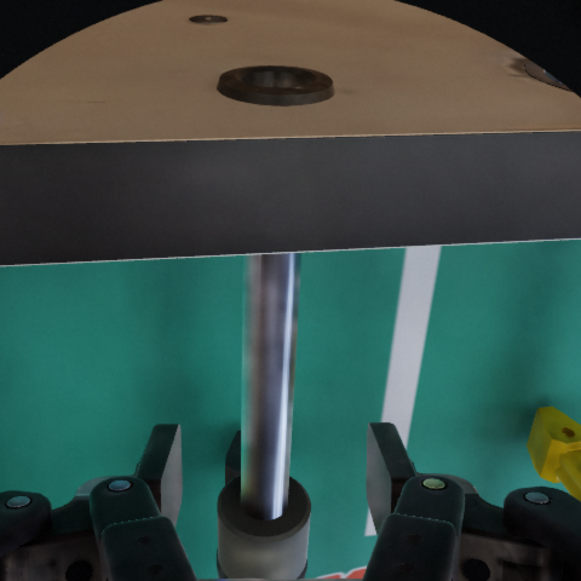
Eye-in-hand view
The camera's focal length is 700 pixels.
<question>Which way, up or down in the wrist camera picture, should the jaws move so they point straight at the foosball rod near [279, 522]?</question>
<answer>Down</answer>
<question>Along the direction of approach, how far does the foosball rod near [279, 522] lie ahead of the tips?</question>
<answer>3.3 centimeters</answer>
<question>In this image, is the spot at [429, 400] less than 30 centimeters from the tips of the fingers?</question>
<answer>Yes</answer>
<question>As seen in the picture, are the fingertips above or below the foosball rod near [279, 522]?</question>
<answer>Above</answer>
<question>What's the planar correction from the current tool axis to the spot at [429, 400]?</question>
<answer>7.3 centimeters to the right and 3.1 centimeters down</answer>
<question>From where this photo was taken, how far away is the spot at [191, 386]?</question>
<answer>30.2 centimeters</answer>
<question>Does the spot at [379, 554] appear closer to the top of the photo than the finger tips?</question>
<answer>No</answer>
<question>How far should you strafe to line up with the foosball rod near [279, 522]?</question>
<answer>0.2 centimeters to the right</answer>
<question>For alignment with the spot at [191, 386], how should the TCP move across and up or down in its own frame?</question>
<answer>3.5 centimeters to the left and 1.7 centimeters down</answer>
